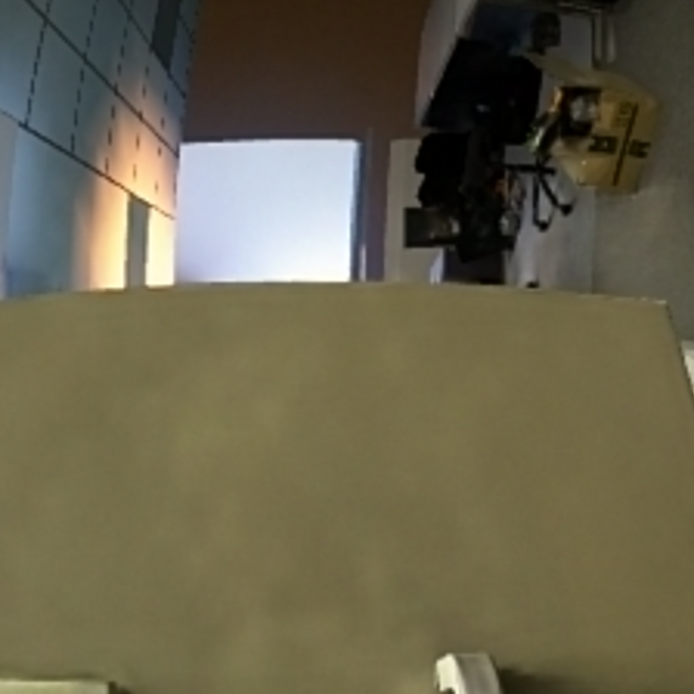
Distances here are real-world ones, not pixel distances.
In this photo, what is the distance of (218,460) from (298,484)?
2.5cm

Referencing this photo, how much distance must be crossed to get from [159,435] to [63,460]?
0.103 ft

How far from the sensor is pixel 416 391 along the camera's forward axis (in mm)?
196

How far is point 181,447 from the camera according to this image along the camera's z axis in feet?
0.607

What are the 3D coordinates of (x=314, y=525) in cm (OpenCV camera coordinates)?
(-1.0, 4.8, 17.1)

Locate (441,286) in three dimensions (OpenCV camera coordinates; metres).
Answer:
(0.032, -0.021, 0.222)

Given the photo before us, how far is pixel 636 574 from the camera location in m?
0.161

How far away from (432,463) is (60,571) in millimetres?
111

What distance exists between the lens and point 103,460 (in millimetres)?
183

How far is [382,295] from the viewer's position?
219 millimetres

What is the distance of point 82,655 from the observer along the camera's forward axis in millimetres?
149

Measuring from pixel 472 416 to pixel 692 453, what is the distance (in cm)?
7.4

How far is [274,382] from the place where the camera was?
0.198 m

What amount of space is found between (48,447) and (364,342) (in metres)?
0.104

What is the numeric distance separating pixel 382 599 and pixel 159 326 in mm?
115

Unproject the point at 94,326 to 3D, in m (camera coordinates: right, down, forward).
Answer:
(-0.086, -0.010, 0.212)

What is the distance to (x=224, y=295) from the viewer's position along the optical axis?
0.219 metres

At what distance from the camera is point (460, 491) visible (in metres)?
0.177
